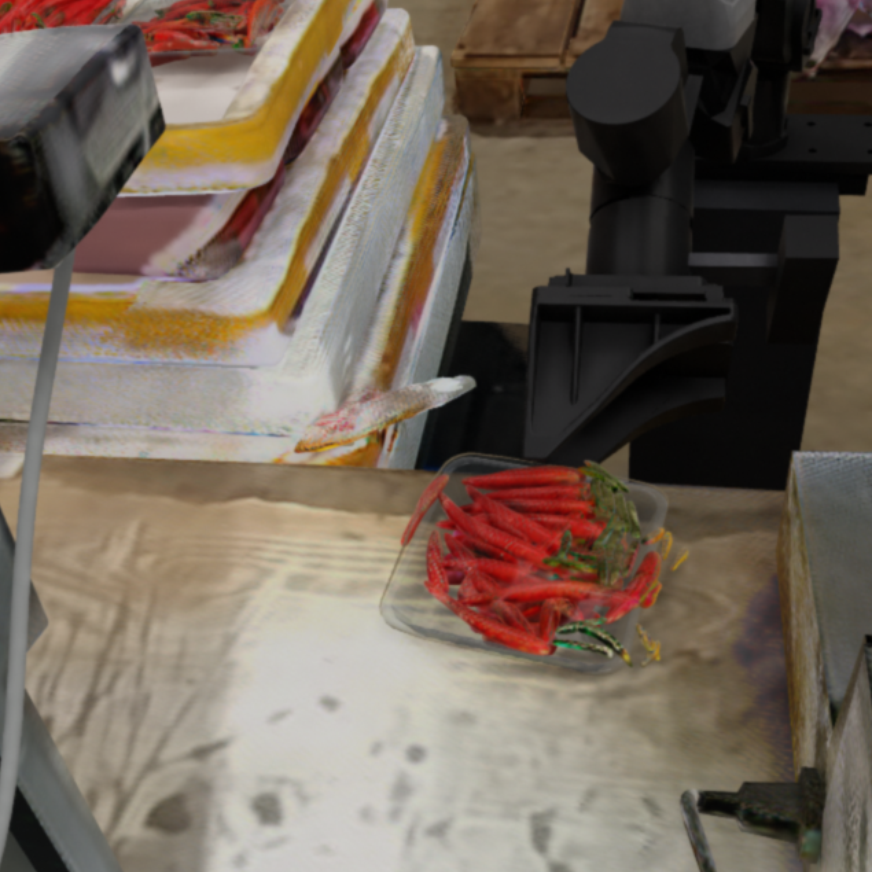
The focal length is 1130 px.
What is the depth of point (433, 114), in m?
0.931
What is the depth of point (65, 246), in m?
0.210
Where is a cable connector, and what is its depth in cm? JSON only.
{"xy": [788, 808], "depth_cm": 40.6}
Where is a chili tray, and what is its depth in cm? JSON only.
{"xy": [526, 577], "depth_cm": 52.2}
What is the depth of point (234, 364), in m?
0.654
